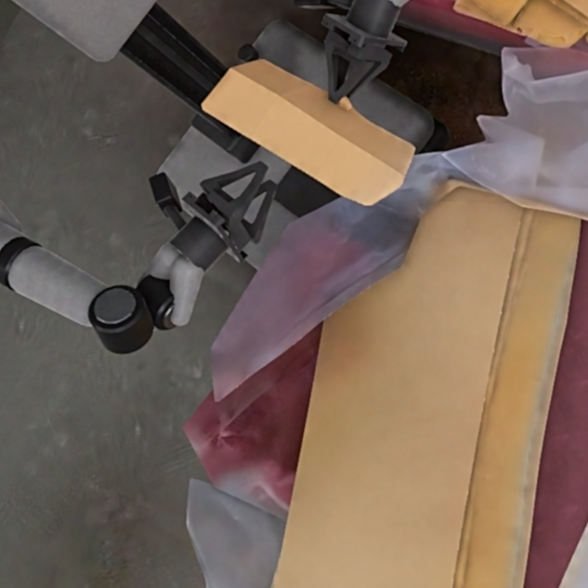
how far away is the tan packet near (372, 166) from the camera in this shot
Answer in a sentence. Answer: The distance between the lens and the tan packet near (372, 166) is 1.04 meters.
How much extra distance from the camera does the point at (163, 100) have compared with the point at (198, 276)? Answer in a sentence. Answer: The additional distance from the camera to the point at (163, 100), beyond the point at (198, 276), is 1.21 meters.
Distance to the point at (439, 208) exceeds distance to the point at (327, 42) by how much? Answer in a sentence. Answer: Behind the point at (327, 42), at a greater camera distance, sits the point at (439, 208), by 0.28 meters.
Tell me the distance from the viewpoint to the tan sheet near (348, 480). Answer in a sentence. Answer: The photo places the tan sheet near (348, 480) at a depth of 1.30 meters.
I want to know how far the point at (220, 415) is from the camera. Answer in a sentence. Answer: The point at (220, 415) sits 1.47 meters from the camera.
